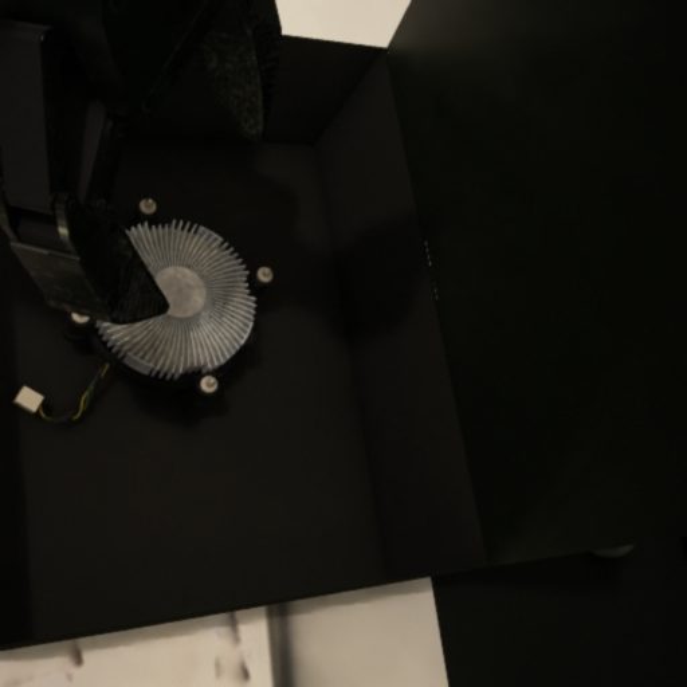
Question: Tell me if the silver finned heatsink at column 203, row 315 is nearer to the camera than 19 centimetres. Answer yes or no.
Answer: No.

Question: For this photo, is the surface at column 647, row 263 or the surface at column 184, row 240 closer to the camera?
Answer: The surface at column 647, row 263 is in front.

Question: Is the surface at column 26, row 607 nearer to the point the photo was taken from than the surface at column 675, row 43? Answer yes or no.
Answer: No.

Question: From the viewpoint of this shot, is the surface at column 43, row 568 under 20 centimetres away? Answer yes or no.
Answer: No.

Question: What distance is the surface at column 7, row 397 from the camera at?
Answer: Its depth is about 46.3 centimetres.

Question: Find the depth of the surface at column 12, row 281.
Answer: Somewhere near 48.3 centimetres.

